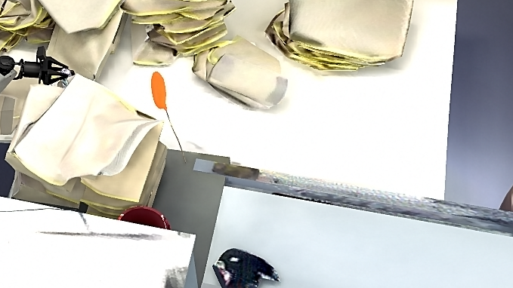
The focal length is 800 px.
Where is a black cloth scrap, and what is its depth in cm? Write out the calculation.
Pixel: (248, 266)
Edge pixels: (220, 284), (264, 259)
Apparent size = sqrt((264 - 220)^2 + (284 - 259)^2) = 51 px
Physical size: about 15.1 cm
Depth = focal length * physical size / apparent size = 800 * 15.1 / 51 = 236.9 cm
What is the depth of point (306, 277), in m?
2.325
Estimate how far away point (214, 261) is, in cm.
239.1
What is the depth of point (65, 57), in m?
2.981
